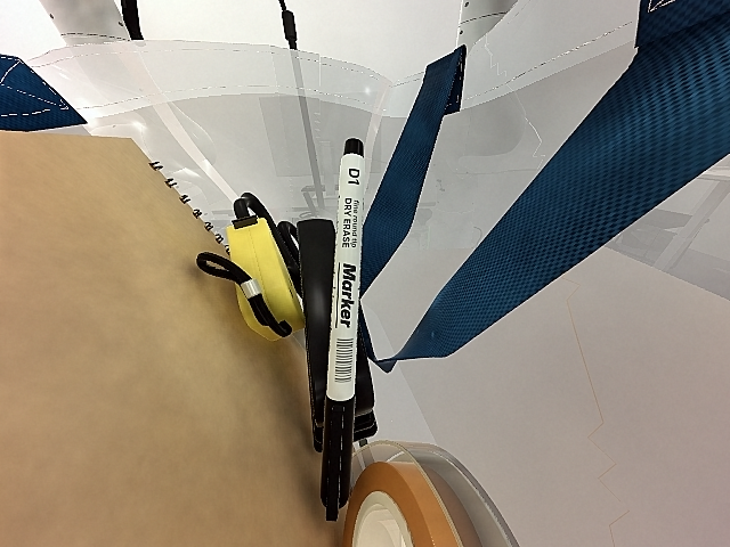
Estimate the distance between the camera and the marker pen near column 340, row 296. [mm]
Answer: roughly 78 mm
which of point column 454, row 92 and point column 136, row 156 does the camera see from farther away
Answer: point column 454, row 92
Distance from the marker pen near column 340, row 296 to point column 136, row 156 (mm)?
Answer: roughly 110 mm
